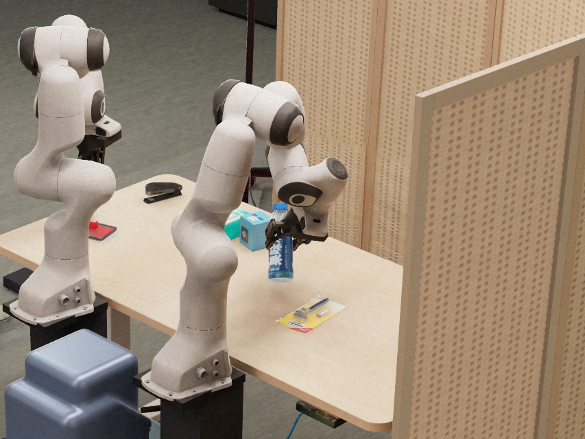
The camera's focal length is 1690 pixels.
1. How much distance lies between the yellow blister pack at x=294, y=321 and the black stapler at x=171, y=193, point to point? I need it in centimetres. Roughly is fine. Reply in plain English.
Around 85 centimeters.
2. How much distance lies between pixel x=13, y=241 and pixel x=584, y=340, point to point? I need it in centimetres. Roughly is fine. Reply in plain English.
Around 172 centimeters.
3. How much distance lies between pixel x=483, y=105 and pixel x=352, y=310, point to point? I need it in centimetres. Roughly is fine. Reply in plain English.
Around 134 centimeters.
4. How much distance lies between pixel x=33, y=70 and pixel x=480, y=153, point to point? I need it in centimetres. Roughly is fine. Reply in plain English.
Around 136 centimeters.
